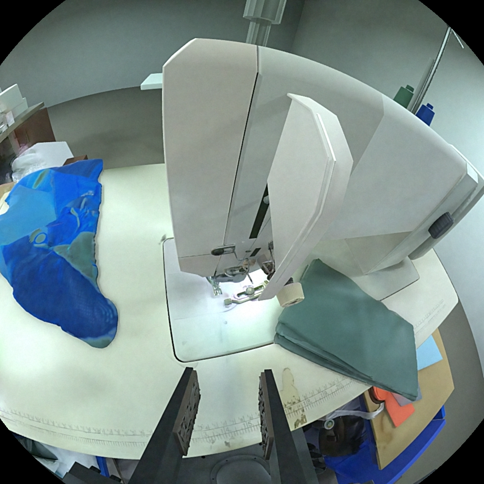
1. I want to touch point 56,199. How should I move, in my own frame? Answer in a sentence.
Your fingertips get to point 56,199 if you move the hand 0.352 m to the left, 0.151 m up and 0.193 m forward.
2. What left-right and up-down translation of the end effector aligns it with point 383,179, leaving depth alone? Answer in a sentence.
Getting the TCP in line with point 383,179 takes 0.105 m to the right and 0.125 m up.
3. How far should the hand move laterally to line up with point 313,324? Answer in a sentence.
The lateral move that lines the hand up with point 313,324 is 0.101 m to the right.
